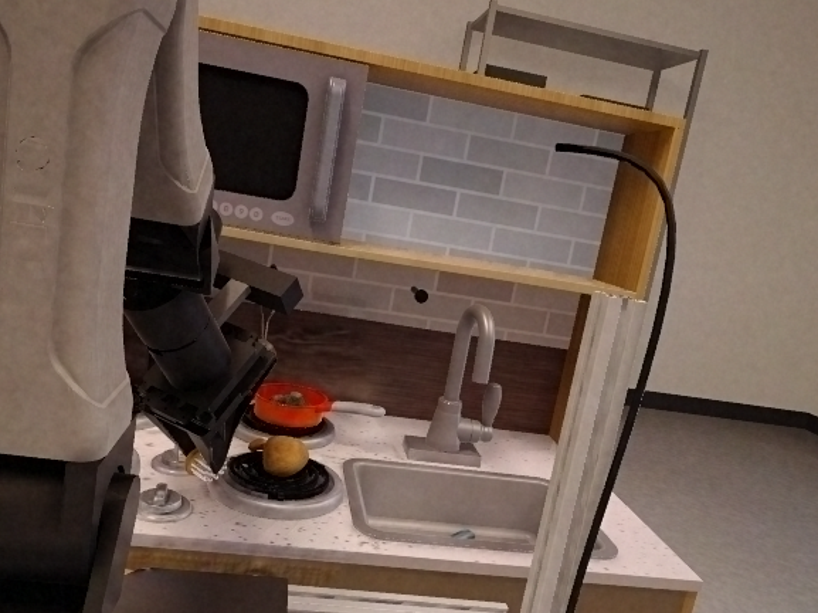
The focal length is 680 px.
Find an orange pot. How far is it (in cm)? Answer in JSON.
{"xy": [301, 420], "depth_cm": 80.7}
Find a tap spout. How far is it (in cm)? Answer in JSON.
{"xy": [485, 344], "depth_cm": 76.1}
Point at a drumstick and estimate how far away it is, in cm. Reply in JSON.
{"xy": [284, 460], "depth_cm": 66.8}
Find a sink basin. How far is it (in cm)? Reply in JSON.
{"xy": [516, 504], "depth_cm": 82.0}
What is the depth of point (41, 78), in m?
0.24
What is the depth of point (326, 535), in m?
0.61
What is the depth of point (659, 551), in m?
0.70
